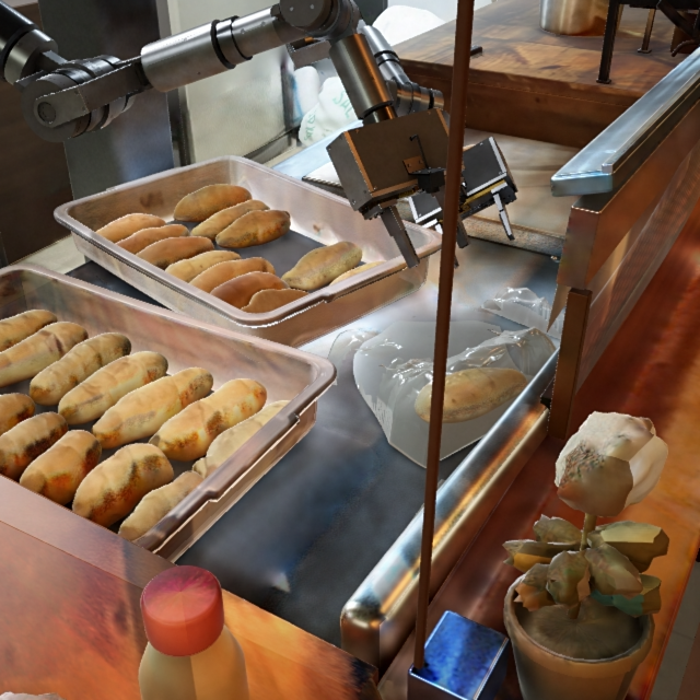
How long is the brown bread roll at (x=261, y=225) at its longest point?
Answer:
0.4 feet
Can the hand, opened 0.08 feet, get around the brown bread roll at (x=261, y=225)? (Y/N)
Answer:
N
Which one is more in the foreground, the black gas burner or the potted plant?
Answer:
the potted plant
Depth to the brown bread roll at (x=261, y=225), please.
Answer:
4.3 feet
